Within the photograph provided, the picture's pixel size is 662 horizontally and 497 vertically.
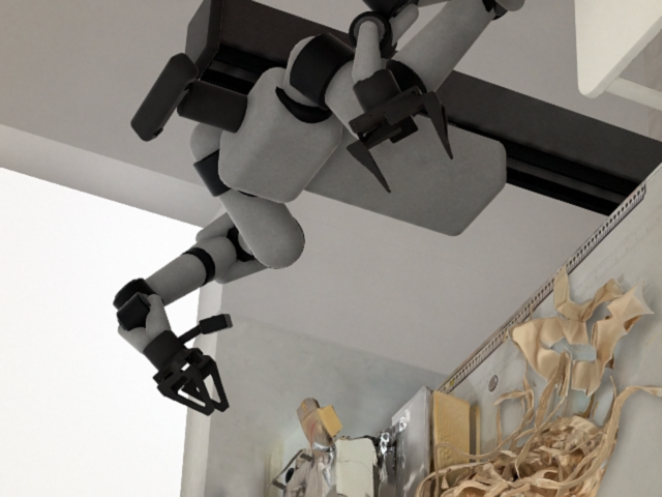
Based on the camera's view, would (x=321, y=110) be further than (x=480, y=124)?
No

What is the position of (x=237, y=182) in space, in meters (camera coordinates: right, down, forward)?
(-0.140, -0.098, 2.984)

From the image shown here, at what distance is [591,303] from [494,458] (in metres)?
0.24

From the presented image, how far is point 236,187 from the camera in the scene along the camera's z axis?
3.00 m

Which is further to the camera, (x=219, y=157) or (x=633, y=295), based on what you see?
(x=219, y=157)

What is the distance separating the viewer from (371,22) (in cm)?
261.6

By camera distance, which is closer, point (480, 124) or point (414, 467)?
point (414, 467)

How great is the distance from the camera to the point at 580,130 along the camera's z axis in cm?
319.8

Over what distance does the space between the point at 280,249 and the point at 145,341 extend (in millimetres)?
251

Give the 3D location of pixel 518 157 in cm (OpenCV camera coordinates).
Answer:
(29.8, -14.4, 316.5)

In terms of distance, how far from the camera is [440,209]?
3068 mm

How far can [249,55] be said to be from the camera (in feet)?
9.78

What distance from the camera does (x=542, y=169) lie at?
125.23 inches

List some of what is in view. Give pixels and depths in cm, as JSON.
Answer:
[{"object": "wide beige fabric strip", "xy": [583, 375], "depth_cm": 260.1}, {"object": "tan scrap", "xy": [577, 312], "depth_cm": 266.1}]

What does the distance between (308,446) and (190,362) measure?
23.4 cm

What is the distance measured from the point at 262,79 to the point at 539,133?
49.6 centimetres

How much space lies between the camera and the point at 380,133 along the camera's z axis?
2.64 metres

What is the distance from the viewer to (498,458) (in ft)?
8.78
